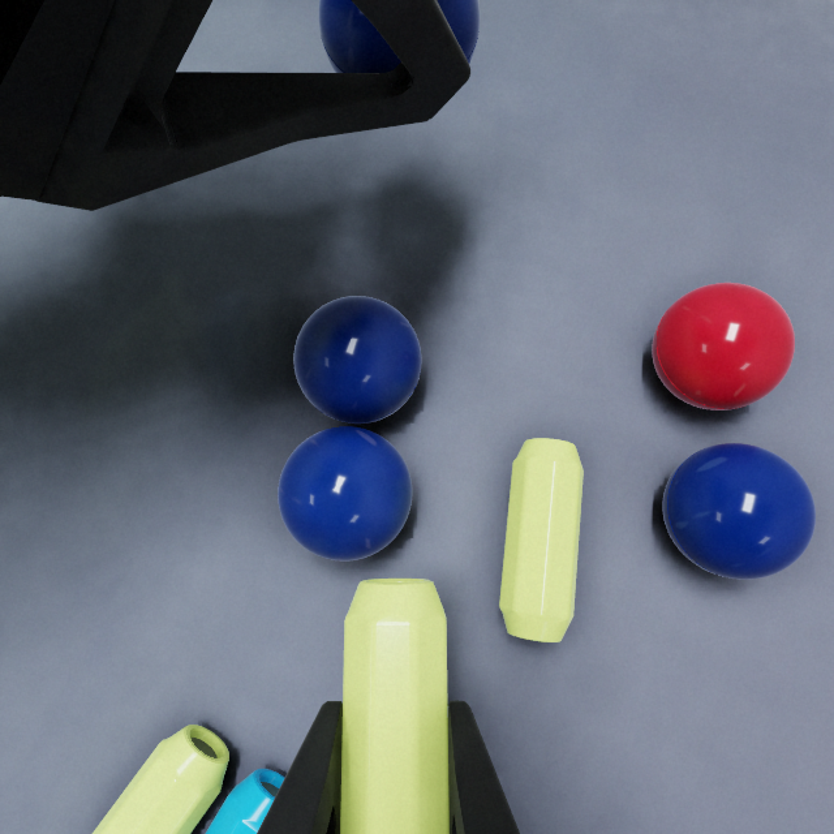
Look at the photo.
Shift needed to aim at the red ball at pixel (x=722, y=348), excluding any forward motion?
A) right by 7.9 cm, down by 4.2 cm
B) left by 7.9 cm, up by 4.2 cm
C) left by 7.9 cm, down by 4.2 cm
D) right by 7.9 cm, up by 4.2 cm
D) right by 7.9 cm, up by 4.2 cm
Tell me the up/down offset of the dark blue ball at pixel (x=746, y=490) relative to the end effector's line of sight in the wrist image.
Up by 1.7 cm
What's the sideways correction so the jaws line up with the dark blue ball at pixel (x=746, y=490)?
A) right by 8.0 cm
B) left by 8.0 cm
A) right by 8.0 cm
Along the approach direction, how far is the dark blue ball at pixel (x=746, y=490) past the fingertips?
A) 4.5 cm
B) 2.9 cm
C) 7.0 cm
A) 4.5 cm
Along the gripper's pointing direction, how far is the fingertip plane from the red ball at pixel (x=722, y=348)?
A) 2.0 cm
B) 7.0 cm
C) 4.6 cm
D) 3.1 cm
B) 7.0 cm
